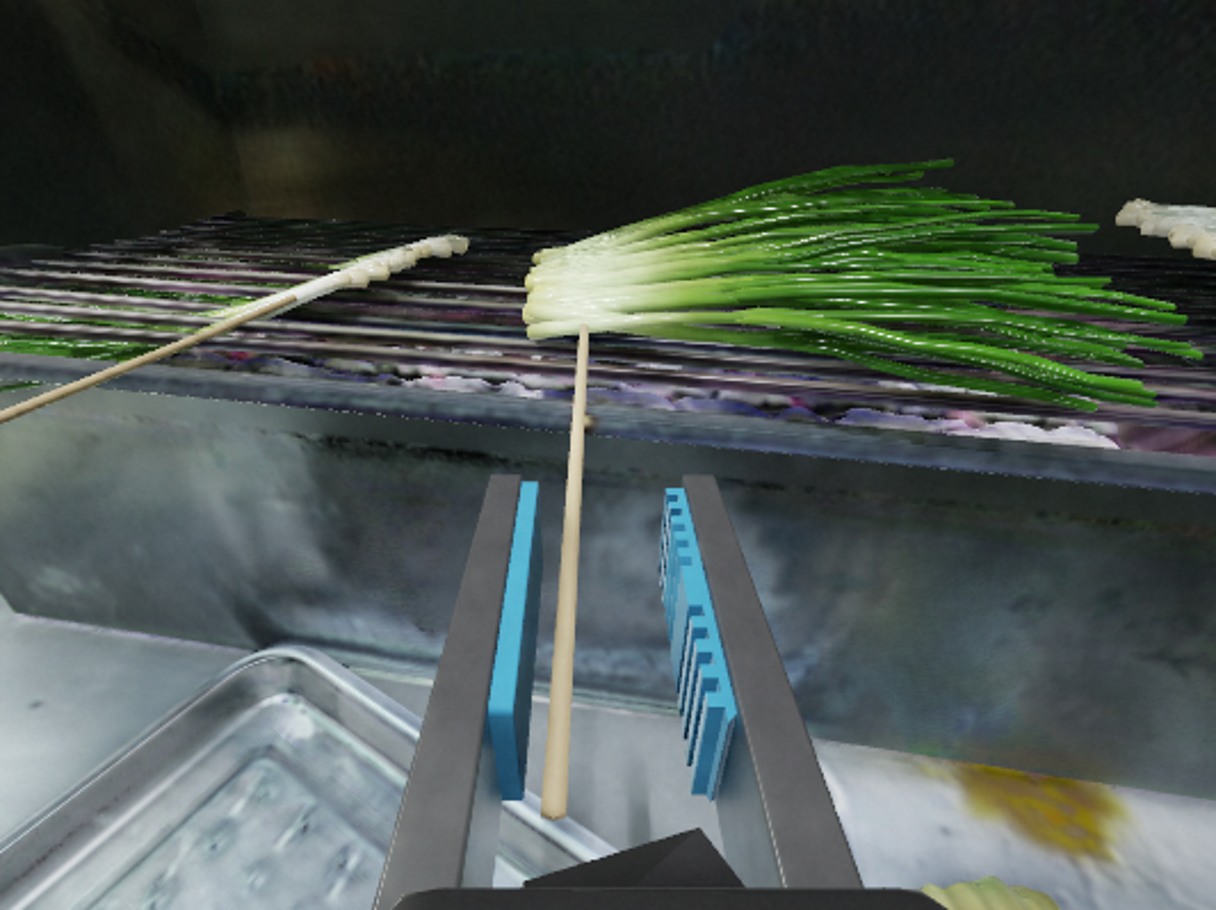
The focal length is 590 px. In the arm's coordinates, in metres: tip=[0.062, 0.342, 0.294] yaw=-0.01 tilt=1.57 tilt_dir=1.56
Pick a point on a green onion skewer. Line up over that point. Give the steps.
Green onion skewer: at (571, 290)
Where the gripper would land: below the image
Offset right in the image ≈ -0.008 m
Offset up in the image ≈ 0.142 m
Image right, in the arm's axes = (cos(yaw), sin(yaw)) = (cos(-0.01), sin(-0.01)) = (1.000, -0.010)
Image up, in the arm's axes = (-sin(yaw), cos(yaw)) = (0.010, 1.000)
Move = offset right × image right + offset up × image up = -0.008 × (1.000, -0.010) + 0.142 × (0.010, 1.000) = (-0.007, 0.142) m
Goal = tip + move = (0.062, 0.342) + (-0.007, 0.142) = (0.055, 0.484) m
Length of the move = √((-0.007)² + 0.142²) = 0.142 m
Lined up before the move (within 0.02 m)? 0.142 ≥ 0.02, so no
